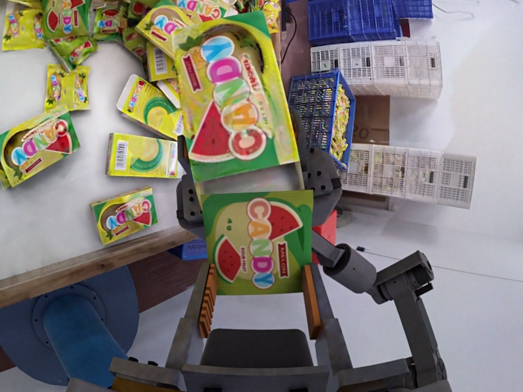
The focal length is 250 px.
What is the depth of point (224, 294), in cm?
13.7
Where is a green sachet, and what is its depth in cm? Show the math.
Position in the image: (254, 245)
Endpoints: (206, 245), (311, 241)
Span in pixels = √((311 - 206)² + (245 - 241)²) = 105 px
True span ≈ 5.6 cm
Distance = focal length · true span / span in pixels = 250 · 5.6 / 105 = 13.3 cm
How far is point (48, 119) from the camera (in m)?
0.192
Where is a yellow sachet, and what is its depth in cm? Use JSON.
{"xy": [77, 93], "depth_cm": 23.7}
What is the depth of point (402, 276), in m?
0.445
